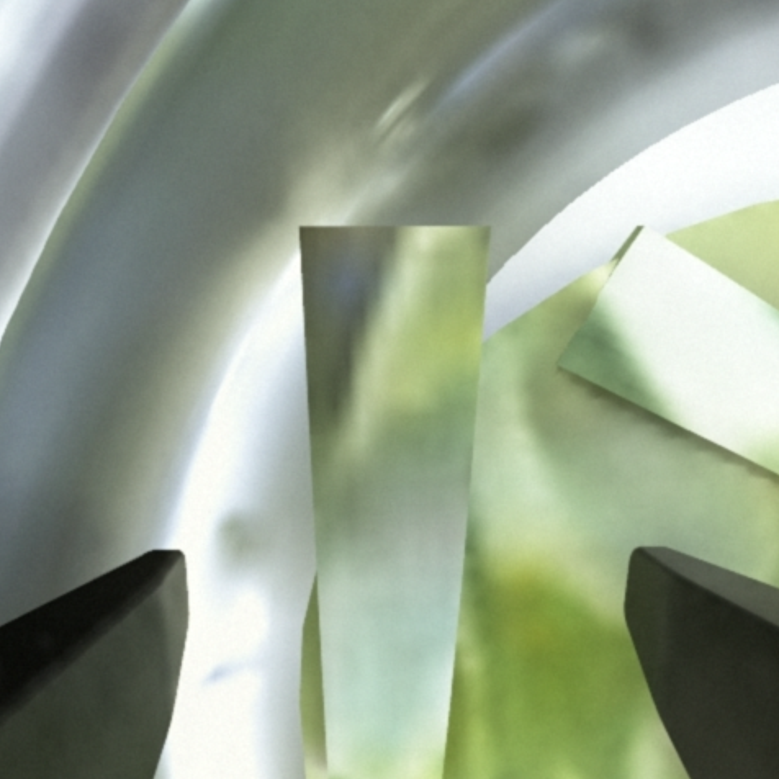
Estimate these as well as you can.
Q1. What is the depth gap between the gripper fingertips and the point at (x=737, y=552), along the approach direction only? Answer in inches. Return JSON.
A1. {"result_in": 0.4}

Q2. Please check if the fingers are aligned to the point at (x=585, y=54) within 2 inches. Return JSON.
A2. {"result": false}

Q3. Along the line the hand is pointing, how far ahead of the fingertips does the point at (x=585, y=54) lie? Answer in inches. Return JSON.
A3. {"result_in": 1.8}

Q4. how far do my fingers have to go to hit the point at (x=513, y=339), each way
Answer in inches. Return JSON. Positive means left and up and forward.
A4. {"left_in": -0.6, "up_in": 1.1, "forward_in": 0.8}

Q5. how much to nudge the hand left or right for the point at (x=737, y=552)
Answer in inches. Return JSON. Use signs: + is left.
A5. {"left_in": -1.9}

